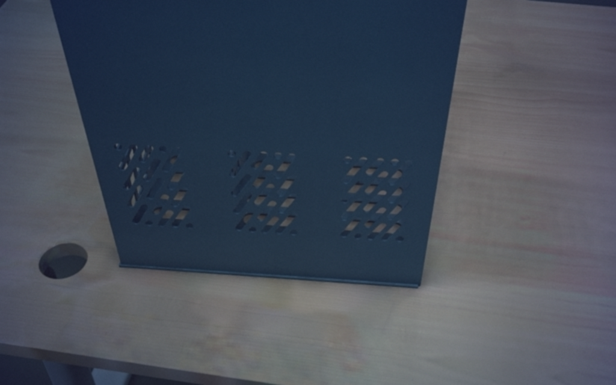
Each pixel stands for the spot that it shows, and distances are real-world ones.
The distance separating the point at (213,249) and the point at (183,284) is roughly 4.2 centimetres.
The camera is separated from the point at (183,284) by 62.0 centimetres.
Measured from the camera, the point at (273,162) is 53.6 centimetres away.
